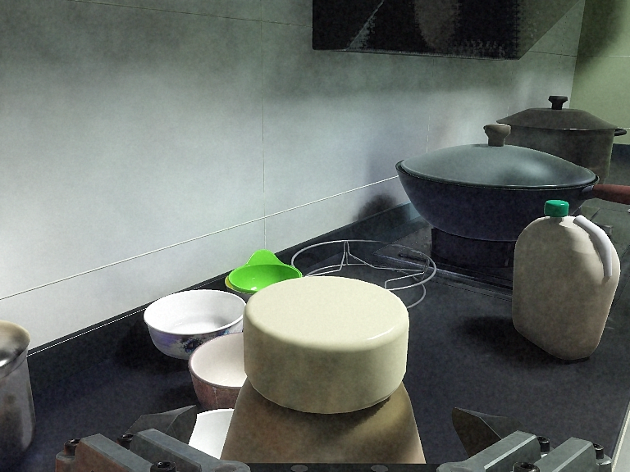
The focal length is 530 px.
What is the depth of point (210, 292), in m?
0.74
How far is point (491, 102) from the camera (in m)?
1.62
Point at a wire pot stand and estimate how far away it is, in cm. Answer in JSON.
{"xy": [417, 302], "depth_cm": 82.9}
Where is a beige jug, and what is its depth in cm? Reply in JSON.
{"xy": [569, 309], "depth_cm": 64.6}
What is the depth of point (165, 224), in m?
0.71
